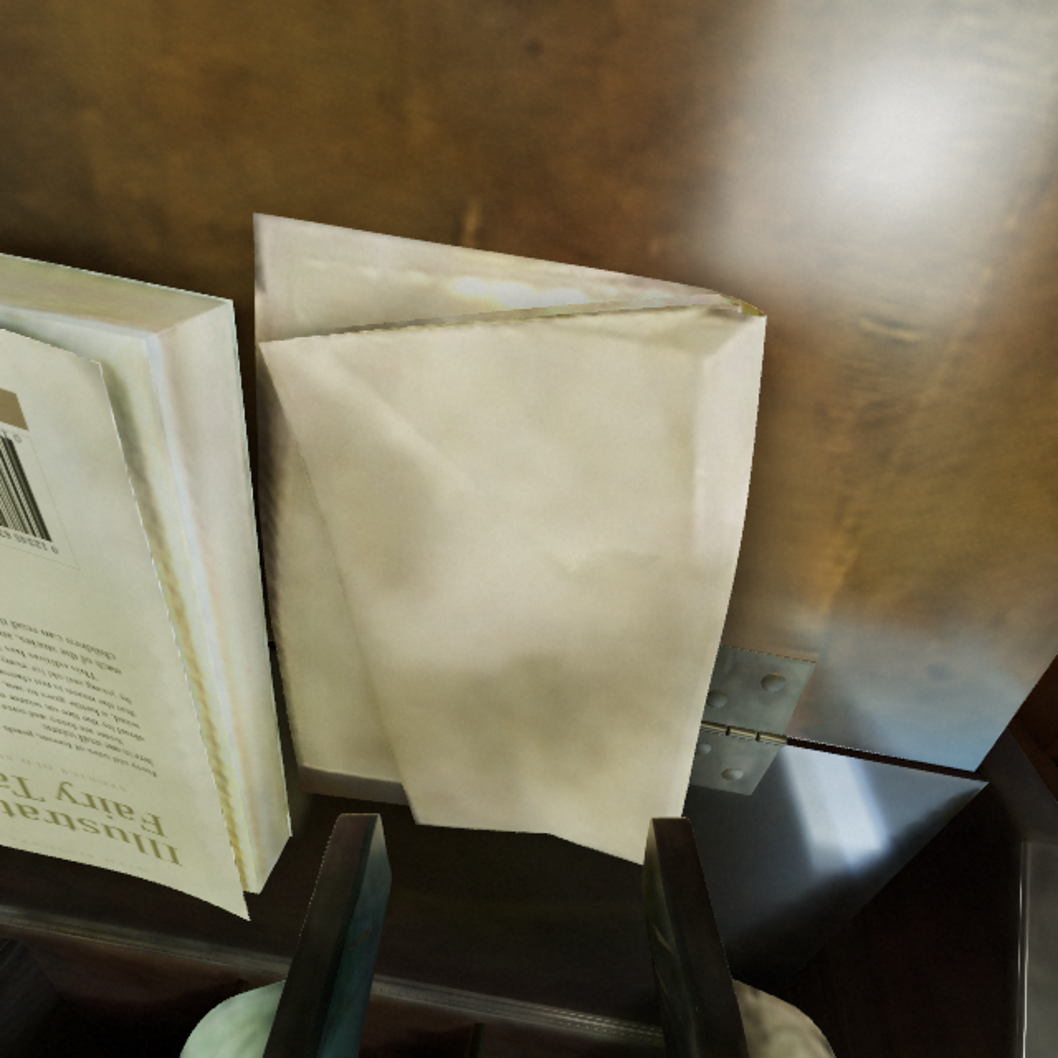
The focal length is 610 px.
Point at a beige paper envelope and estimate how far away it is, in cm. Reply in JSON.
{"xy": [506, 420], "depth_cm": 12.1}
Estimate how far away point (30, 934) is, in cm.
30.0
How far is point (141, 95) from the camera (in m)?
0.12
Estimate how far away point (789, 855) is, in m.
0.21
